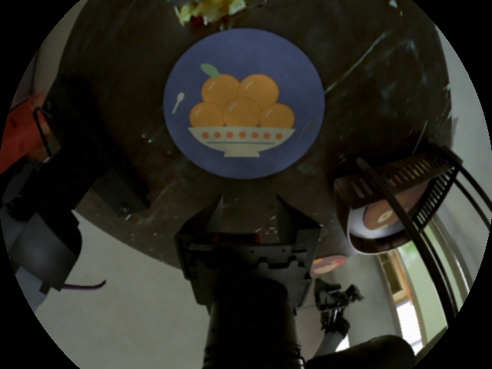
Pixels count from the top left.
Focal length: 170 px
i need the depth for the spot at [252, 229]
The spot at [252, 229] sits about 27.5 cm away.
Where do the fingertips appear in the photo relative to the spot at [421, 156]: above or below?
In the photo, the fingertips are below the spot at [421, 156].
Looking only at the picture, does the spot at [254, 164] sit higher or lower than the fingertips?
In the picture, the spot at [254, 164] appears higher than the fingertips.
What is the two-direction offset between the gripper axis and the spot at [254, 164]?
Slide 0.6 cm right and 4.6 cm up.
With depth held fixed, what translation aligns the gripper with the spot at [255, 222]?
Shift 1.1 cm right and 5.4 cm down.
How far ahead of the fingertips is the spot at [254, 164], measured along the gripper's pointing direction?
It's 0.6 cm.
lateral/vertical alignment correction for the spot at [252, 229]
About 0.7 cm right and 7.1 cm down.
